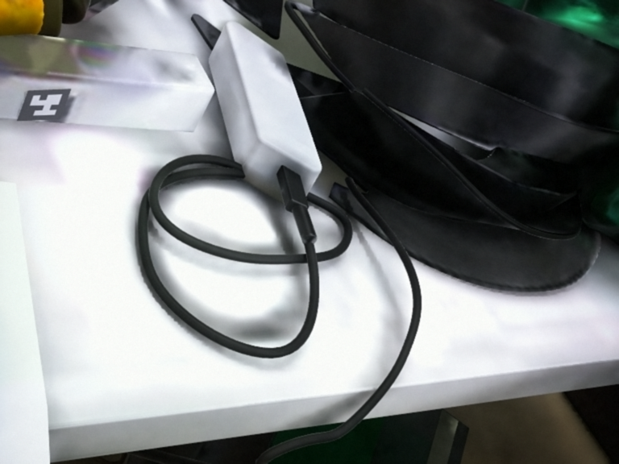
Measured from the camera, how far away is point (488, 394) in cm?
62.9

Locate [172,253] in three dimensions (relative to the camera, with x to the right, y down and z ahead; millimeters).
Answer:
(-59, 9, 582)

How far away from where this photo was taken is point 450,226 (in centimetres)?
68.4

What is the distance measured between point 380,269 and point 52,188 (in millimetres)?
159

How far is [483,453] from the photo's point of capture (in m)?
1.72

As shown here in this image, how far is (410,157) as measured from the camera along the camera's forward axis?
25.77 inches

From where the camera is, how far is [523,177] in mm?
751

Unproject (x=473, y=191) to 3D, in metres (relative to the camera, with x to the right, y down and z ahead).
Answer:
(0.078, -0.019, 0.643)

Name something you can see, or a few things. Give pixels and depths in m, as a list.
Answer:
- charger (259, 134): 0.629 m

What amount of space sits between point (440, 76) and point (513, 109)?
0.04m

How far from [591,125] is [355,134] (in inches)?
4.57

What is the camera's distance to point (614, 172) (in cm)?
69.8

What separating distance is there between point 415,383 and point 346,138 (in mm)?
144

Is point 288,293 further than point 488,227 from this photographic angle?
No

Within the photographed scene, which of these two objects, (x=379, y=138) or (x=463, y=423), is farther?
(x=463, y=423)

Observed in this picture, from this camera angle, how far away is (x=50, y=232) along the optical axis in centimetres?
55.8

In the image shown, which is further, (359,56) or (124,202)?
(359,56)

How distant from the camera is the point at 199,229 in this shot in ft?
1.97
